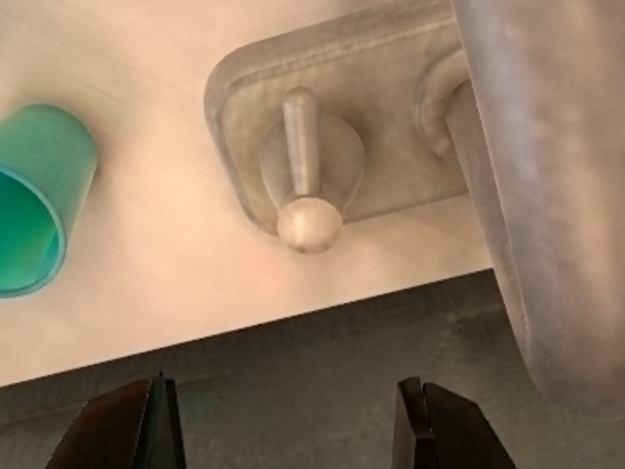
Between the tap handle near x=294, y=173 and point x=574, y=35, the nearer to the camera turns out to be point x=574, y=35.
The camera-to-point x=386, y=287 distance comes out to 270 millimeters.
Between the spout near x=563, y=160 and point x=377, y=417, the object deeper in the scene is point x=377, y=417.
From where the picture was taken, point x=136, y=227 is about 260 millimeters away.
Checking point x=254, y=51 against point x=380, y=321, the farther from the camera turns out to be point x=380, y=321.
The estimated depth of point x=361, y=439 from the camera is 295 millimeters.
